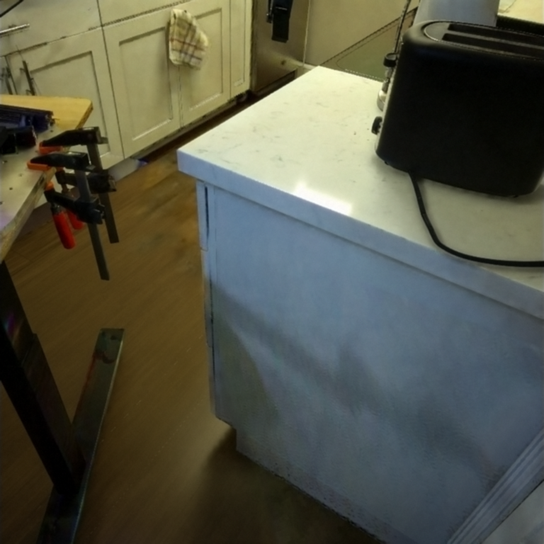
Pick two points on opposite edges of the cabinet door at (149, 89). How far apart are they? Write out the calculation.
True span ≈ 57.1 cm
Opposite edges: (137, 15), (158, 140)
Span in pixels = √((158 − 137)² + (140 − 15)²) = 127 px
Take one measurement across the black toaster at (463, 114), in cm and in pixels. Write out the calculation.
True span ≈ 22.8 cm
Opposite edges: (451, 186), (480, 24)
Span in pixels = √((480 − 451)² + (186 − 24)²) = 165 px
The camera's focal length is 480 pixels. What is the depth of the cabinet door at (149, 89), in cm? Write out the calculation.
Depth = focal length × true span / span in pixels = 480 × 57.1 / 127 = 215.8 cm
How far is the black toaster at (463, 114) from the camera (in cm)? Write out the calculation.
Depth = focal length × true span / span in pixels = 480 × 22.8 / 165 = 66.3 cm
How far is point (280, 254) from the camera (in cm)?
81.2
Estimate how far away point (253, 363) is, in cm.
105.4
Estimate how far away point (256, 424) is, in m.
1.210
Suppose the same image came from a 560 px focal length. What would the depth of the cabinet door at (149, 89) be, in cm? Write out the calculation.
Depth = focal length × true span / span in pixels = 560 × 57.1 / 127 = 251.8 cm
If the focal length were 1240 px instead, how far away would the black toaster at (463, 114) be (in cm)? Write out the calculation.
Depth = focal length × true span / span in pixels = 1240 × 22.8 / 165 = 171.3 cm
